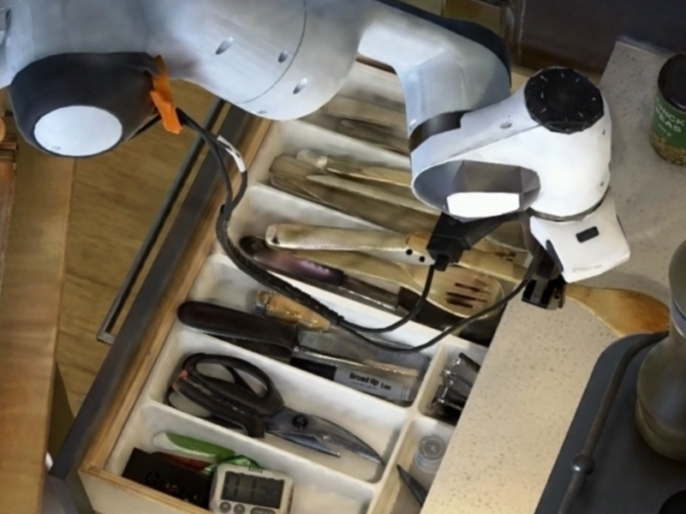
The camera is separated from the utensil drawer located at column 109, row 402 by two hundred thirty-one centimetres.
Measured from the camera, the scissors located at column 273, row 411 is two hundred thirty-seven centimetres away.
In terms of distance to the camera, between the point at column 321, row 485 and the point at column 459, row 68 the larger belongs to the point at column 321, row 485.
